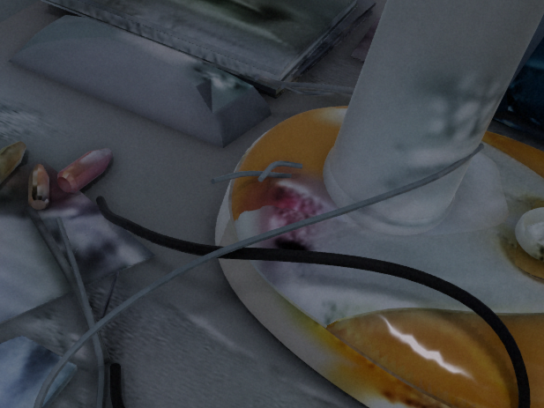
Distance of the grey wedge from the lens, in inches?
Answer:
19.0 inches
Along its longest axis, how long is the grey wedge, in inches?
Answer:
6.9 inches
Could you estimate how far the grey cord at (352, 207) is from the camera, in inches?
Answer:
12.7 inches
